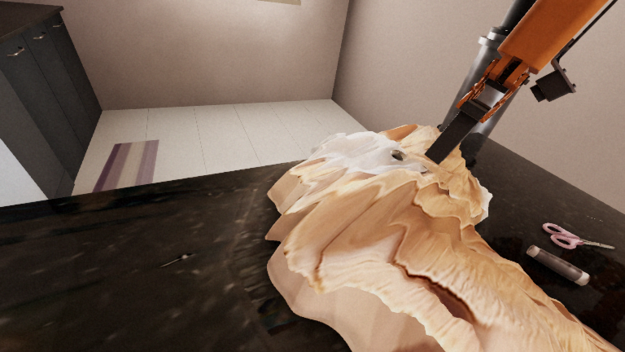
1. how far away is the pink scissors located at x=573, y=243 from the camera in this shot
329 mm
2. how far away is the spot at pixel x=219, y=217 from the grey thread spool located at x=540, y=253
393 mm
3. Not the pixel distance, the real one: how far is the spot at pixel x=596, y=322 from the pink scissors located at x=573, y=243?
115 mm
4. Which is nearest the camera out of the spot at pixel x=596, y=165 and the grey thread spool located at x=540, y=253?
the grey thread spool located at x=540, y=253
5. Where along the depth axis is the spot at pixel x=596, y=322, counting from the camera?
251 mm
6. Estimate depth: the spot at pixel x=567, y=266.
284 mm
